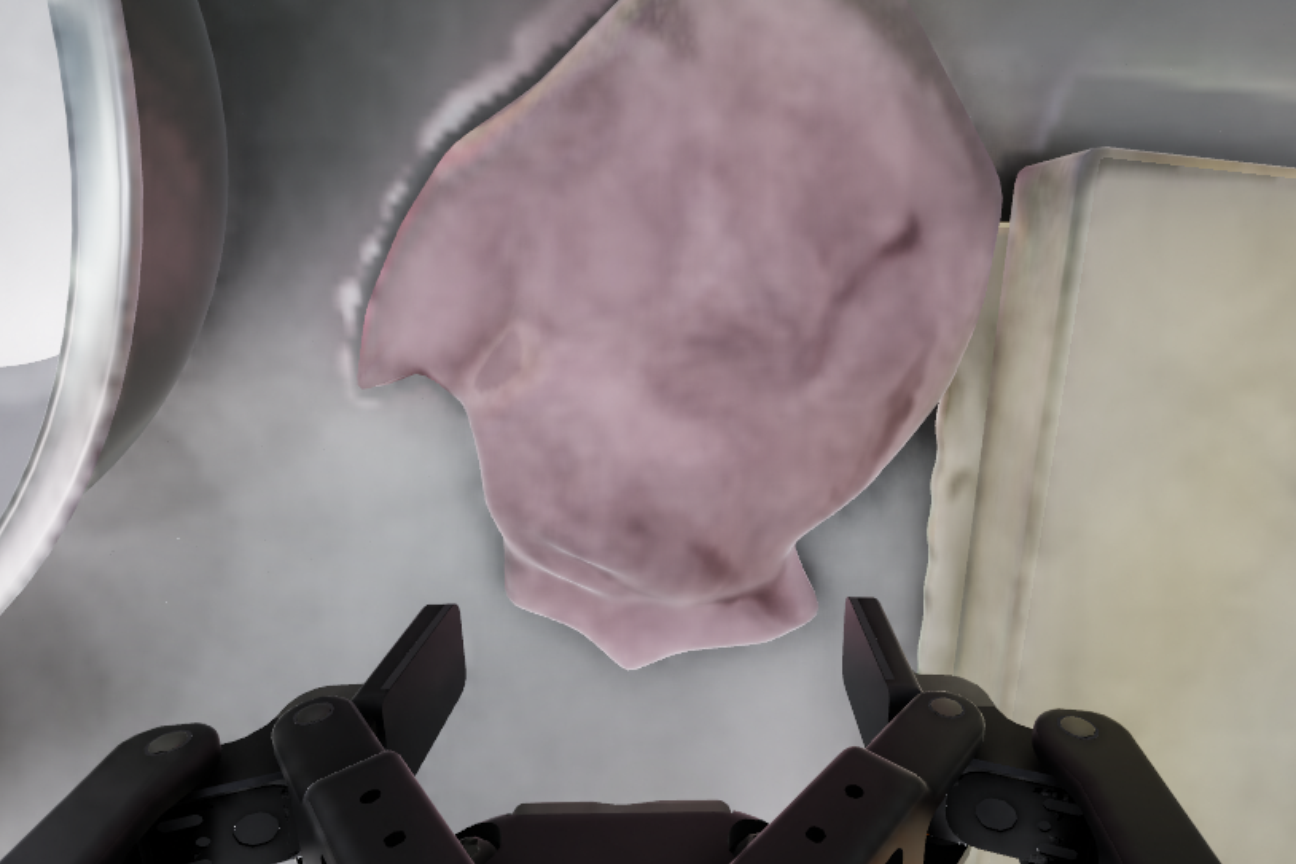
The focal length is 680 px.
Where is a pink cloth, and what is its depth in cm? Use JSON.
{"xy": [618, 279], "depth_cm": 14.6}
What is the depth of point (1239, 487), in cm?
14.2
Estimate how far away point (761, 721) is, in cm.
20.3
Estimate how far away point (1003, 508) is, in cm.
16.0
